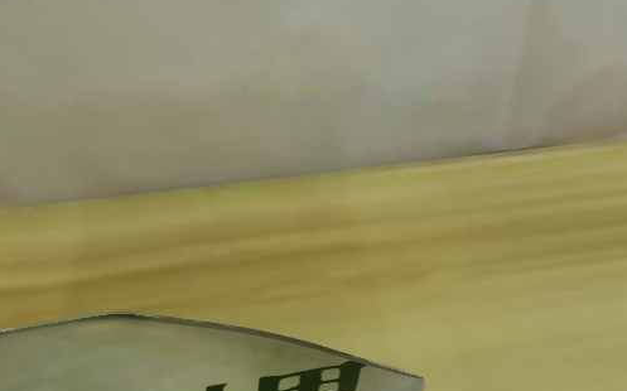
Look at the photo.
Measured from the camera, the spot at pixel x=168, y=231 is 376 mm away.
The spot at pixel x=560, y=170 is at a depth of 381 mm.
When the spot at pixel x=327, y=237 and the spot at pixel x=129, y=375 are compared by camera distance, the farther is the spot at pixel x=327, y=237.
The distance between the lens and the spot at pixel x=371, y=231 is 362 mm.
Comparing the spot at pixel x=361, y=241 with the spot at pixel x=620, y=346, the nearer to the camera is the spot at pixel x=620, y=346.
